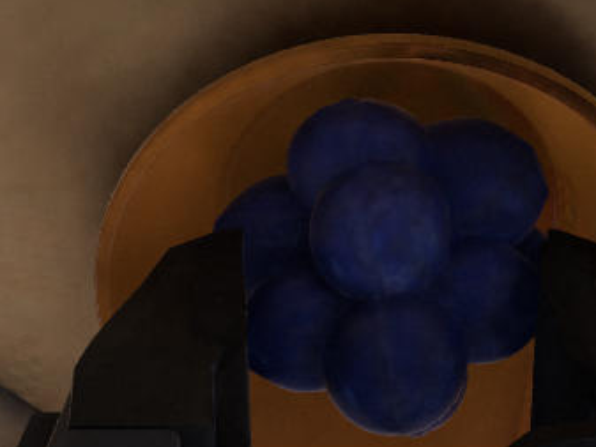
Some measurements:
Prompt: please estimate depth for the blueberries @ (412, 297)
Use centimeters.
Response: 15.3 cm.

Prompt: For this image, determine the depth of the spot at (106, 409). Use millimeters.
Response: 124 mm.

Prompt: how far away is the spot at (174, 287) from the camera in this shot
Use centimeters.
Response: 14.9 cm.

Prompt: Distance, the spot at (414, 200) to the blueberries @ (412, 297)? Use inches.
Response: 0.5 in.

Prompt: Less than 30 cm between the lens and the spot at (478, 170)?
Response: Yep.

